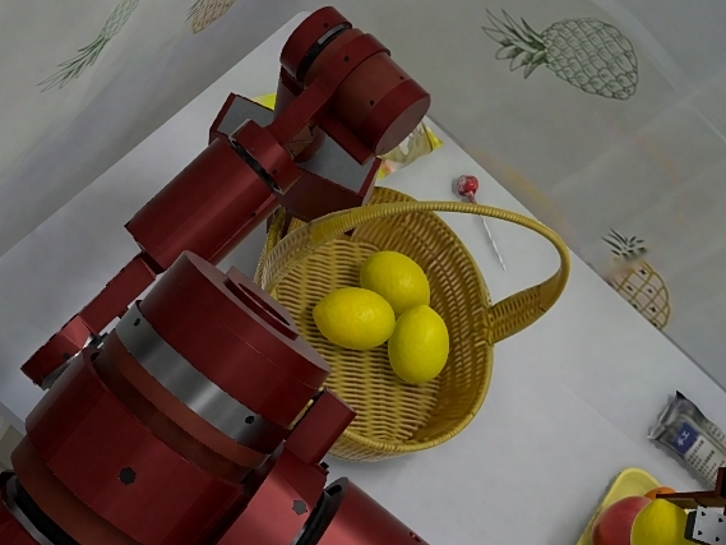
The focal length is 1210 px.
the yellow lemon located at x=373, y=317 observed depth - 114 centimetres
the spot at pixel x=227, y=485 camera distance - 50 centimetres
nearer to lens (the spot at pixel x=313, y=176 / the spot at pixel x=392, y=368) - the spot at pixel x=313, y=176
